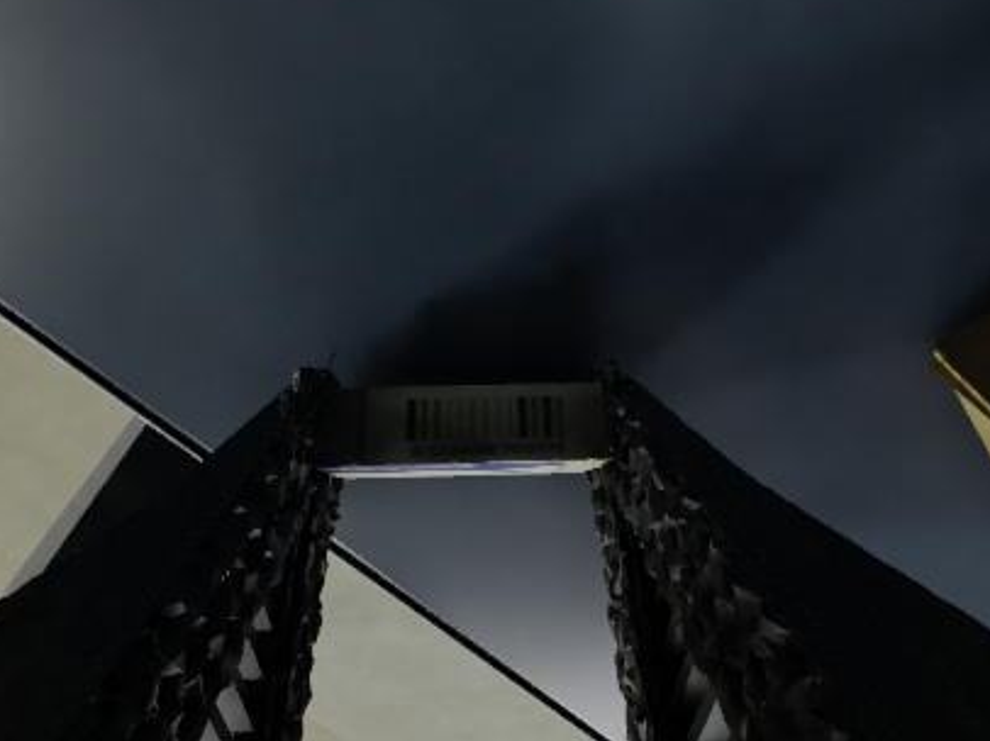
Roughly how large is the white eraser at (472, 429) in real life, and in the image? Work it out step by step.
Actual span ≈ 3.8 cm
Endpoints: (322, 433), (604, 426)
Apparent span = √((604 − 322)² + (433 − 426)²) = 282 px
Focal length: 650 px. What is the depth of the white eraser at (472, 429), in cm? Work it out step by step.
Depth = focal length × actual span / apparent span = 650 × 3.8 / 282 = 8.8 cm
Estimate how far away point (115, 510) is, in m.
0.280
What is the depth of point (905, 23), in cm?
8.2
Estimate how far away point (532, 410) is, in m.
0.089
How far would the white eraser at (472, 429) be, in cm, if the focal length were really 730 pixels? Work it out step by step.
Depth = focal length × actual span / apparent span = 730 × 3.8 / 282 = 9.8 cm
